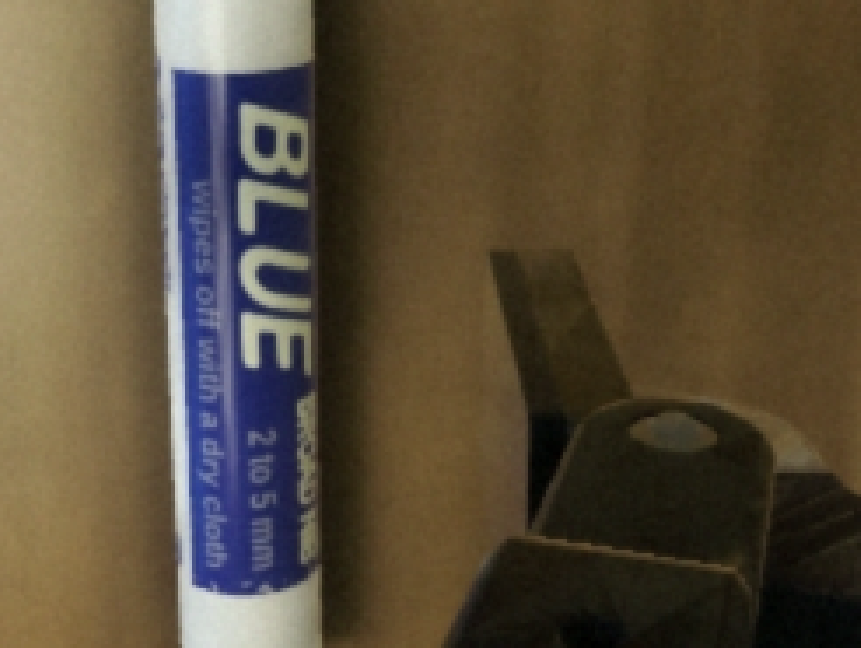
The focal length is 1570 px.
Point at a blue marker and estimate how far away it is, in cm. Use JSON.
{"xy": [236, 383], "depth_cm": 17.6}
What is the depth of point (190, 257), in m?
0.174
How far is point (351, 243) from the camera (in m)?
0.190
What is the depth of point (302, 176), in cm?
17.4
